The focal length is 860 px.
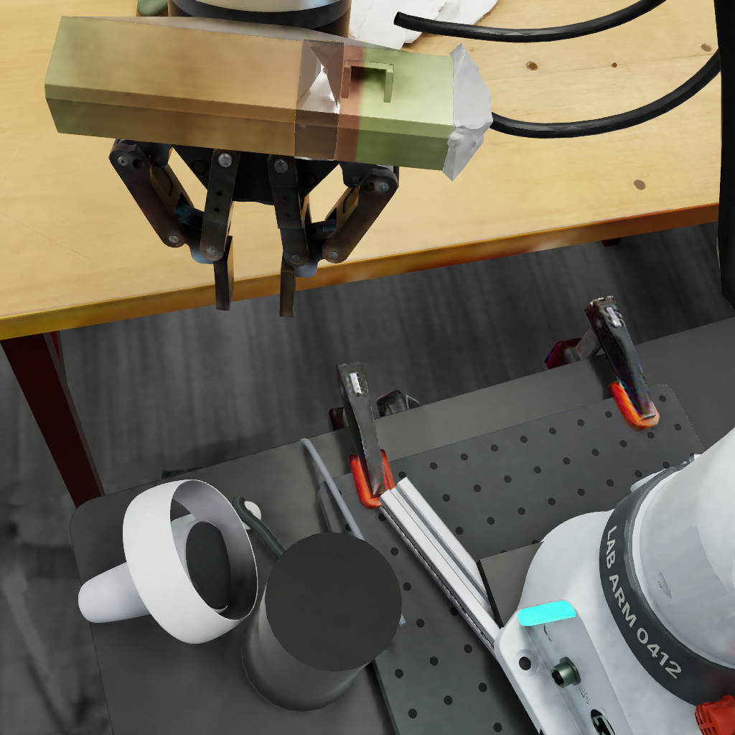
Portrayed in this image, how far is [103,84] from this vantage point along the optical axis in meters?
0.276

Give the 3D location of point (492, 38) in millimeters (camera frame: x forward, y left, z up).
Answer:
(348, -50, 133)

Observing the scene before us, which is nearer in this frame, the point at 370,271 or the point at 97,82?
the point at 97,82

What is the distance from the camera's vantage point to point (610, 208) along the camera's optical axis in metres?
0.623

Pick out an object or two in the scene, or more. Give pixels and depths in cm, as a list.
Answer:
- controller (222, 551): 53.5 cm

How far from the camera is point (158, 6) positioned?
1.983ft

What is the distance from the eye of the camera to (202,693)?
0.580 m

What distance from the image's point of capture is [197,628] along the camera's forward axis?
470mm

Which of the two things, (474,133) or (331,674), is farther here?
(331,674)

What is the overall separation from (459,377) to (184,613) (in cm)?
112.0

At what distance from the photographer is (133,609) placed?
52.0 cm

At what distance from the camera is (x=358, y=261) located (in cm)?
57.3

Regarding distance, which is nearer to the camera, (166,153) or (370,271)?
(166,153)

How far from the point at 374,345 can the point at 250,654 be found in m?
1.020

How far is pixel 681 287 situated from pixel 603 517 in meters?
1.283

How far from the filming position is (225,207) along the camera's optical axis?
16.05 inches

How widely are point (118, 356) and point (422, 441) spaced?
3.052 ft

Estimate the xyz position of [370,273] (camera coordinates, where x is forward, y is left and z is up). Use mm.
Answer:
(591, -2, 64)
